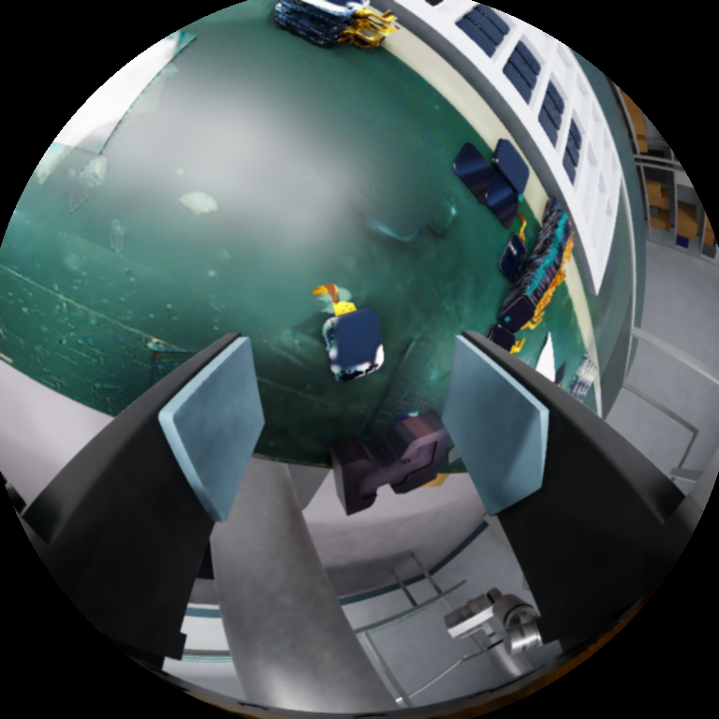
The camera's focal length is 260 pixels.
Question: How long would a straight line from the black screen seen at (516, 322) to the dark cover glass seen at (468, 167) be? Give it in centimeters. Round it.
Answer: 15 cm.

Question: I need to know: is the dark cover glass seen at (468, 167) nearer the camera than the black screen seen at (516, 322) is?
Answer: Yep.

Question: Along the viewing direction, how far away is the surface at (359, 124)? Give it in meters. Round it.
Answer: 0.11 m.

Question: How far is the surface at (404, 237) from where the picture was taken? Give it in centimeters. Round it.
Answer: 15 cm.

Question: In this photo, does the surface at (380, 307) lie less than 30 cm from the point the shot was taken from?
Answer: Yep.

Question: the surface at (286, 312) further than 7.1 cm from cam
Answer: Yep.

